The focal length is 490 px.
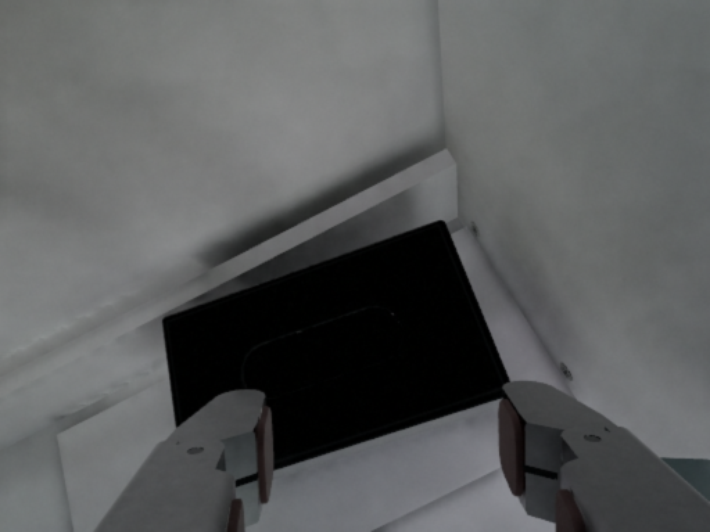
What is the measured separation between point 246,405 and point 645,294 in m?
0.163

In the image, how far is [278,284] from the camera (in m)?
0.335

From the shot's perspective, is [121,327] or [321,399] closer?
[321,399]

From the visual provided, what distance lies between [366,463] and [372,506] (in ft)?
0.098

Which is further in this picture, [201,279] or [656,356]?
[201,279]

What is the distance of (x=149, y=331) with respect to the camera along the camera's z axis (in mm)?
384

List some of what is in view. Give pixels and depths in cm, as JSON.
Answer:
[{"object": "black tissue box", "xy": [354, 351], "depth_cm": 40.3}]

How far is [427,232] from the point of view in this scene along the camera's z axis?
326 millimetres

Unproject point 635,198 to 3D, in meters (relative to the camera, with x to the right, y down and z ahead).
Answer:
(0.096, -0.023, 0.169)

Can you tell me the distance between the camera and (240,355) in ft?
1.058

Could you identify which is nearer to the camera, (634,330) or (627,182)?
(627,182)

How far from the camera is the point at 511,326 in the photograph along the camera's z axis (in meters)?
0.389

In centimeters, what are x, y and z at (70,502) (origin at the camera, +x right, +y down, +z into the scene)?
(-23.8, 19.8, 41.2)

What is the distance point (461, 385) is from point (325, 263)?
0.386 feet

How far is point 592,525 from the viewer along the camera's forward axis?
0.363ft

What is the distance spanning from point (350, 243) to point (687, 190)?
27.6 centimetres

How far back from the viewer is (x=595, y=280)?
232 millimetres

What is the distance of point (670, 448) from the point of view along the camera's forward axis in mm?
244
